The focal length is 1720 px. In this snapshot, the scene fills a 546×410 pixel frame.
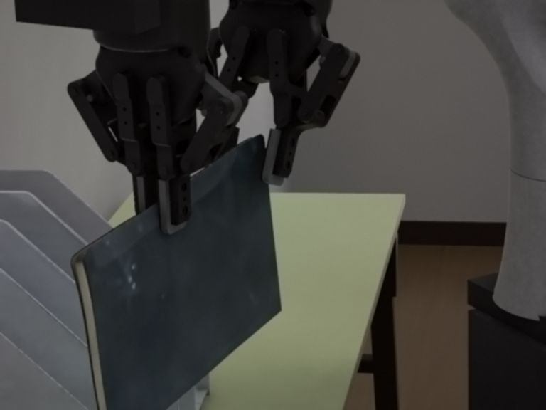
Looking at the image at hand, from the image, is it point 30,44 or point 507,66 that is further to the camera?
point 30,44

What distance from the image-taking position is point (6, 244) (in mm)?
1555

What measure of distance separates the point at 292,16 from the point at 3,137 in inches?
31.20

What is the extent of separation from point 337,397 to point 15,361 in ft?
1.437

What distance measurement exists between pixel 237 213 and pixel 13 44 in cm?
83.3

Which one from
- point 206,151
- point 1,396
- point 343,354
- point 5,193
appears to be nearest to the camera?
point 206,151

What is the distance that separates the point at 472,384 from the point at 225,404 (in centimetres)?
27.3

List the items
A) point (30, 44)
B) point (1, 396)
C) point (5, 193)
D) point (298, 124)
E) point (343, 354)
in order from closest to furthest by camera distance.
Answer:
point (298, 124) < point (1, 396) < point (5, 193) < point (343, 354) < point (30, 44)

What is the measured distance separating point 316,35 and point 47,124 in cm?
96.4

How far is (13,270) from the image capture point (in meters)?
1.561

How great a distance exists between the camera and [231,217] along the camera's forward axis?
1196 millimetres

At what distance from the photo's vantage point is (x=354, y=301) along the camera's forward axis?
1999 mm

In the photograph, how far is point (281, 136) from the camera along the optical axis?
3.934 feet

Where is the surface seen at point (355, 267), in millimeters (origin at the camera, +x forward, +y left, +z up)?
(2115, -101, -76)

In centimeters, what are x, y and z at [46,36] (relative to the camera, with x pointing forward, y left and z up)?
(209.9, 27.6, 20.5)

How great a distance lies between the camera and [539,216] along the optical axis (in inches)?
66.44

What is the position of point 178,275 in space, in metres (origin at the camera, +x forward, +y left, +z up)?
(1.149, 0.063, -0.047)

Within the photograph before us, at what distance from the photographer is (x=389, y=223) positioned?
2278 millimetres

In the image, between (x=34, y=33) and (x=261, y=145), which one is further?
(x=34, y=33)

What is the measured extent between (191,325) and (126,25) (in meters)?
0.254

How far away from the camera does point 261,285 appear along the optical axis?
1.245 metres

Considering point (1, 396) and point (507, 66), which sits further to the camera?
point (507, 66)

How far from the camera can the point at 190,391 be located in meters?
1.659
